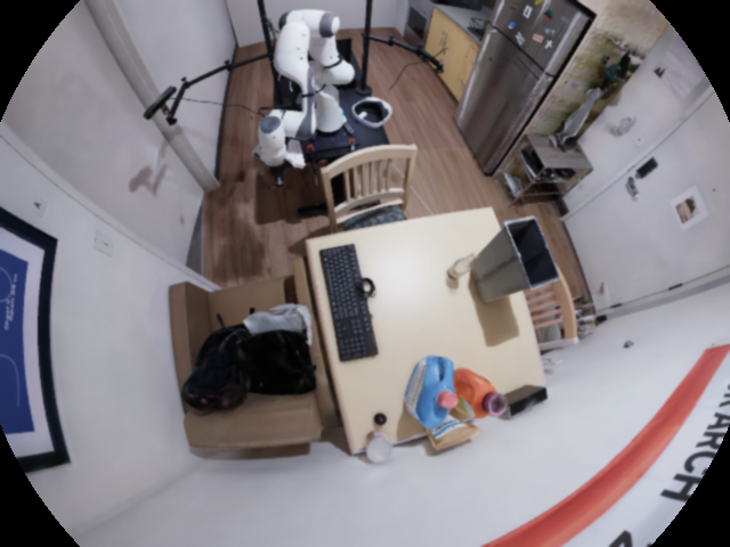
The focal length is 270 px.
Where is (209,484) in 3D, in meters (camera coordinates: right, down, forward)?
(-0.573, 0.778, 0.669)

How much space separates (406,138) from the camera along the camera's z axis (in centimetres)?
227.4

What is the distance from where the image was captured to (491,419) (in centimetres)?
89.4

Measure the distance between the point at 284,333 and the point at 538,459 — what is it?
0.909m

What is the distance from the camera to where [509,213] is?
6.904ft

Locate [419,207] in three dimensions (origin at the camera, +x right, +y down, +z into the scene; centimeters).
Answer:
(42.4, -51.4, 206.3)

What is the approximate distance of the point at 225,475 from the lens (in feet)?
2.517

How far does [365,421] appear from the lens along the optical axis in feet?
3.014

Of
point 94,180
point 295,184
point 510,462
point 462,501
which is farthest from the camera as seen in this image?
point 295,184

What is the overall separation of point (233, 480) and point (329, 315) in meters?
0.773

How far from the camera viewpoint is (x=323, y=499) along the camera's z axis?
57.9cm

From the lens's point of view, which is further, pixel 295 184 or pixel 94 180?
pixel 295 184

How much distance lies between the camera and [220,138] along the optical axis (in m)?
2.166

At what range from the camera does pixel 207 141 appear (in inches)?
71.65

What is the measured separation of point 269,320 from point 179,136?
1.483 m

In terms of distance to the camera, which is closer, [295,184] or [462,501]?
[462,501]

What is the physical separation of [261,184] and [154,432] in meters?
1.925

